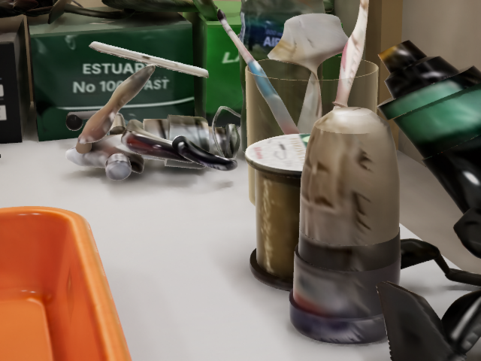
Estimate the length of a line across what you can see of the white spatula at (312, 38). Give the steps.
True size ≈ 3.8 cm
Edges: (298, 65), (326, 13)
Size in pixels = √((326 - 298)² + (65 - 13)²) = 59 px
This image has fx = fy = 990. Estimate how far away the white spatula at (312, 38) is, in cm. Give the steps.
Depth = focal length · true size / size in pixels = 990 · 3.8 / 59 = 63.8 cm
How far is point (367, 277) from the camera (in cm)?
44.9
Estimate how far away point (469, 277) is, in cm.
51.3
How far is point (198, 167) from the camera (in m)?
0.722
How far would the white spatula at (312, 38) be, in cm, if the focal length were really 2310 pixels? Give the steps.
Depth = focal length · true size / size in pixels = 2310 · 3.8 / 59 = 148.8 cm
